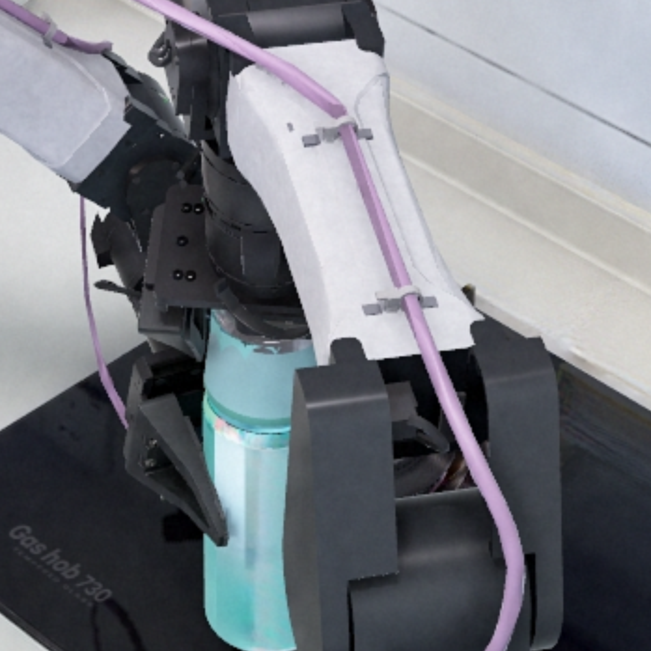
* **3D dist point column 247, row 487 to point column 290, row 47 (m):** 0.339
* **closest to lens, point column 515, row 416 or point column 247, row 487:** point column 515, row 416
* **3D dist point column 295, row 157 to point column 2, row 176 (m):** 0.863
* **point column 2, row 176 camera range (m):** 1.805
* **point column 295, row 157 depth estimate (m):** 0.972
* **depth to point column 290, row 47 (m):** 1.015
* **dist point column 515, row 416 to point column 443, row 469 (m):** 0.664
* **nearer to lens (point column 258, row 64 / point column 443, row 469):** point column 258, row 64
